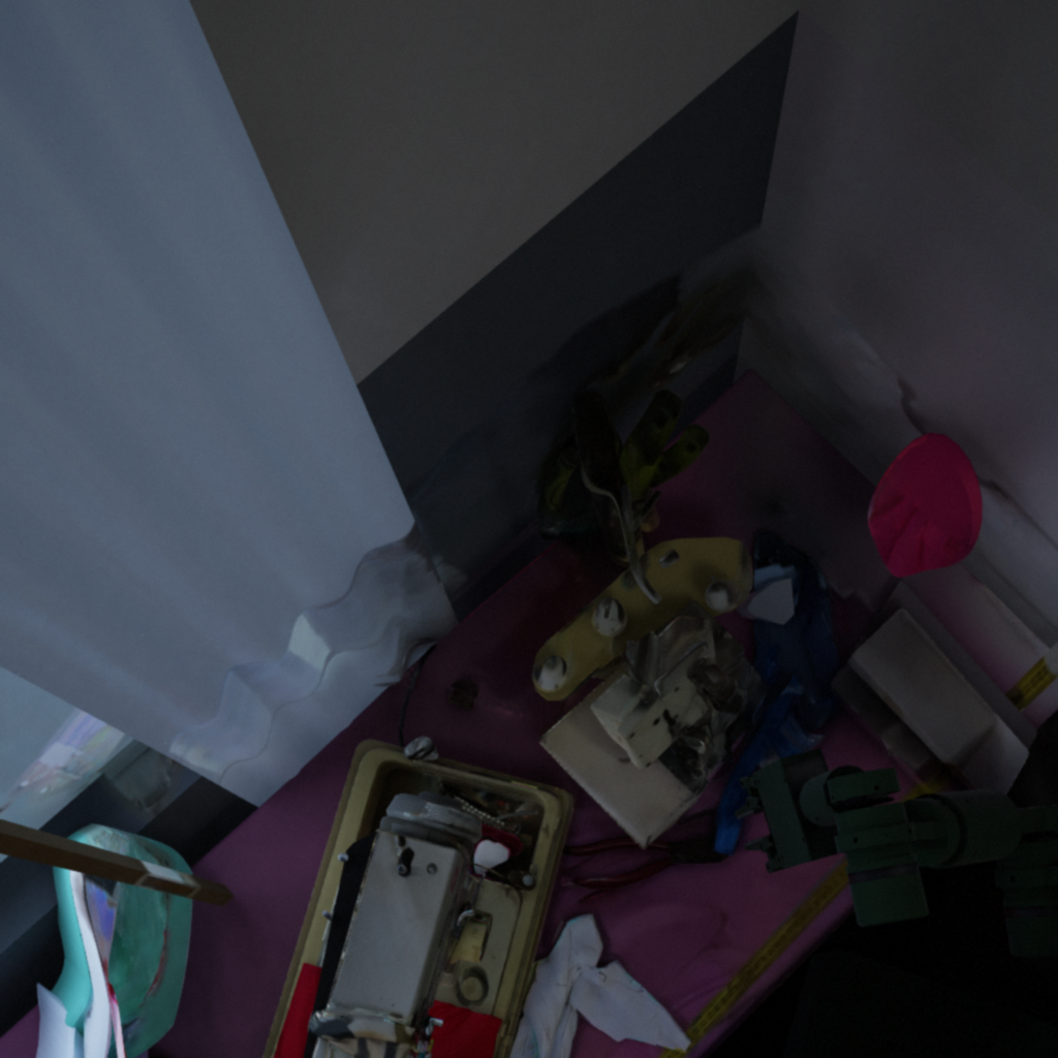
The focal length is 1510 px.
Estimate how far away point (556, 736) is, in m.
1.576
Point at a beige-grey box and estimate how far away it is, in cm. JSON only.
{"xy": [925, 716], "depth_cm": 157.7}
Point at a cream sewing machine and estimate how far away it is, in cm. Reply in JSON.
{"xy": [413, 818], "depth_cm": 137.1}
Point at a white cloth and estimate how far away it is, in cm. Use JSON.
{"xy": [621, 1005], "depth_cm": 156.5}
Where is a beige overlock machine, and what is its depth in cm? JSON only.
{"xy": [649, 730], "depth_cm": 147.1}
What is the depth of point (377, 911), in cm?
133.5
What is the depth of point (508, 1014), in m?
1.502
